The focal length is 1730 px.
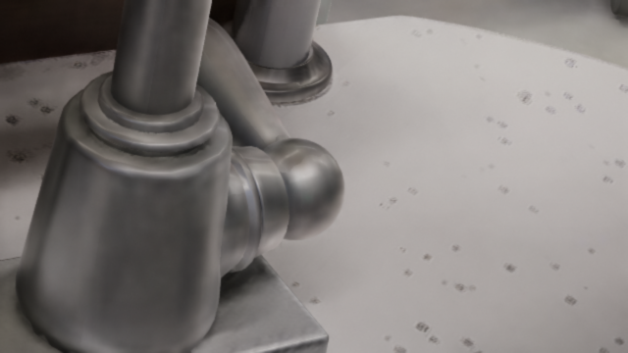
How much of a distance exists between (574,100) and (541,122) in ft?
0.074

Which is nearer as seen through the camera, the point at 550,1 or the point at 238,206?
the point at 238,206

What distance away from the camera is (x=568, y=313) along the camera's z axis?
47.0cm

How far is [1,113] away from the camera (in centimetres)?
49.7

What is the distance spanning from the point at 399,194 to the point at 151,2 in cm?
16.5

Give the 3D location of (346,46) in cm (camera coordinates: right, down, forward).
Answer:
(1.1, -4.3, 57.1)

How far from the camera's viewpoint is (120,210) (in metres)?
0.368

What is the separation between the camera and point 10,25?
20.24 inches

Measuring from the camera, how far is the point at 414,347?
0.444m

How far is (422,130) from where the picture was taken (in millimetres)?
535

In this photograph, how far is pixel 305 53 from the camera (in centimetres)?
53.8

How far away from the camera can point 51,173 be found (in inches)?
14.87

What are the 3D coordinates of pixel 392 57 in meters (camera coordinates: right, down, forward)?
(0.026, -0.039, 0.571)

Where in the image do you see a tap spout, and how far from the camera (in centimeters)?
[164, 68], 36.2 centimeters

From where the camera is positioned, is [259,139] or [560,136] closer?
[259,139]

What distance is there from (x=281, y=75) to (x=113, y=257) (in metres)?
0.171

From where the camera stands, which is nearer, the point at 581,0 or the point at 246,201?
the point at 246,201
